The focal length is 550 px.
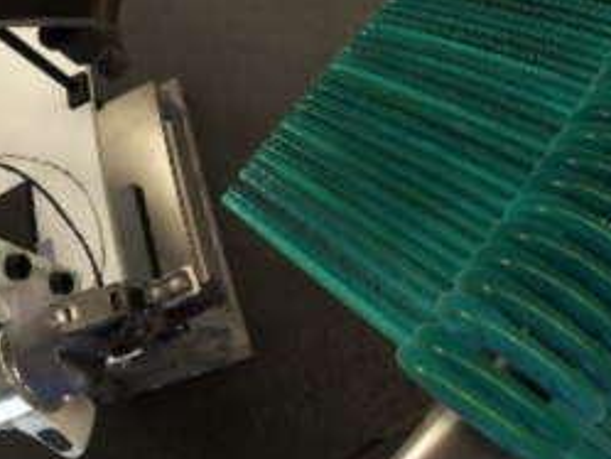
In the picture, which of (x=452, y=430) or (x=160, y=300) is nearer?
(x=452, y=430)

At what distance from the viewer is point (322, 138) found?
1.137 feet

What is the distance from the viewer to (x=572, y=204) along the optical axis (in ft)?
0.43

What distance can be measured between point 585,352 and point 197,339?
1753 mm

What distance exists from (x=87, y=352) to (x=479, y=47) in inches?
14.37

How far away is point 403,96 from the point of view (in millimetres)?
326

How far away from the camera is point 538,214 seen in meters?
0.14

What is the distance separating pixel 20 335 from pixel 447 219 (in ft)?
1.11

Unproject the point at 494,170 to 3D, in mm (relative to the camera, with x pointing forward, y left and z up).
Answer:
(268, -97, 30)

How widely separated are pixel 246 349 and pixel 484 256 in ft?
5.42

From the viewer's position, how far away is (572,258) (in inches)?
4.91

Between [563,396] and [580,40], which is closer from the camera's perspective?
[563,396]

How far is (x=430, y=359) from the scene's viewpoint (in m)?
0.14

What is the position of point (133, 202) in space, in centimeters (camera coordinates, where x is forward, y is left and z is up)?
(160.7, 52.1, 8.1)

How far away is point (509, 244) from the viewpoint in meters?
0.14

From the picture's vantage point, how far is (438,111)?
1.007ft
